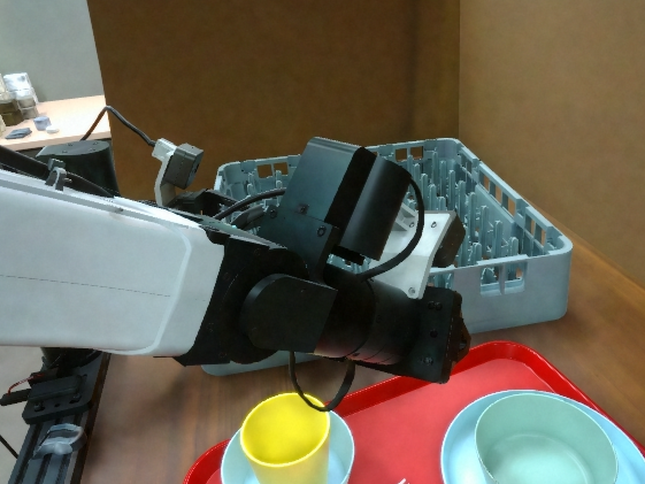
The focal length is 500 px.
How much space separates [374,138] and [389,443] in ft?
2.706

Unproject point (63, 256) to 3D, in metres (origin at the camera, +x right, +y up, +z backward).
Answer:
(-0.083, -0.005, -0.170)

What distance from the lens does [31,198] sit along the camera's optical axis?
16.2cm

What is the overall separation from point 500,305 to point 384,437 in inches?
9.20

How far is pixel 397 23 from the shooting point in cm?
108.8

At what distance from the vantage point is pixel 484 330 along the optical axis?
0.643m

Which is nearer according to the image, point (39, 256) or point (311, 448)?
point (39, 256)

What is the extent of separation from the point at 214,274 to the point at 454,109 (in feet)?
3.663

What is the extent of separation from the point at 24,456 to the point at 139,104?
0.728 metres

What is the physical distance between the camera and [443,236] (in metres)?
0.365

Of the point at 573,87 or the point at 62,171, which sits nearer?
the point at 62,171

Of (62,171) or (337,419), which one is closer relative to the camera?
(62,171)

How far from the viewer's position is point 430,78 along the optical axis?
45.55 inches

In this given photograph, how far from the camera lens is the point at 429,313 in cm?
34.9

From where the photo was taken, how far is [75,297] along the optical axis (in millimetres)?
176

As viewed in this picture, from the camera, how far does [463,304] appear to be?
0.622m

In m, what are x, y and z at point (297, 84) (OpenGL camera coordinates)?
(-0.054, 0.350, -1.103)
